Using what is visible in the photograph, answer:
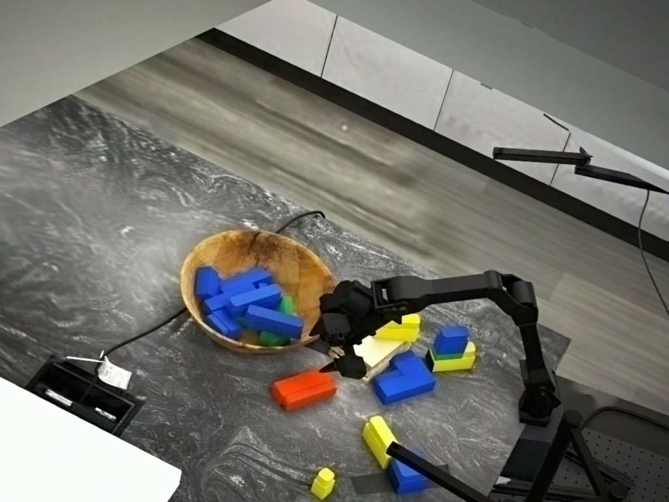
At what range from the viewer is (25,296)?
428.6cm

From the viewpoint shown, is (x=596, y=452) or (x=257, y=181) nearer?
(x=596, y=452)

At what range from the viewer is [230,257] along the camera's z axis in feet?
14.538

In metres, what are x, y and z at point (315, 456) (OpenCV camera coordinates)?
(-0.039, 0.427, 4.152)

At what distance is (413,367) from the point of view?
14.224 ft

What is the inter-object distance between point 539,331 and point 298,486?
757mm

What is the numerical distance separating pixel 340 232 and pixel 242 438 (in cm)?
67.0

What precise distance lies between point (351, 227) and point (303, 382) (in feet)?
5.986

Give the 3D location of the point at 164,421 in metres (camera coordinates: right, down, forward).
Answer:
(-0.352, 0.353, 4.132)

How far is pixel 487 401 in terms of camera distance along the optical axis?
4.353m

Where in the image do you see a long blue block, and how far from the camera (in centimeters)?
(257, 316), 428.4 centimeters

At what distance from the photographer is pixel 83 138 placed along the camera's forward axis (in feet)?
15.259

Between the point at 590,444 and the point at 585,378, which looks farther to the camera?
the point at 585,378

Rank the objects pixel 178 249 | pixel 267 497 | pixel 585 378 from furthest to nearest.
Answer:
pixel 585 378, pixel 178 249, pixel 267 497

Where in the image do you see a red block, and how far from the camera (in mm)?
(305, 391), 4227 mm

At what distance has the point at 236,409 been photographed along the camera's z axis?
419.4 cm

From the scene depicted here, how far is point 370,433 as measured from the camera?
418.3 cm

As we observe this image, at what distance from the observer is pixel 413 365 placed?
433.9 centimetres

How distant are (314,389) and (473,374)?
1.269 feet
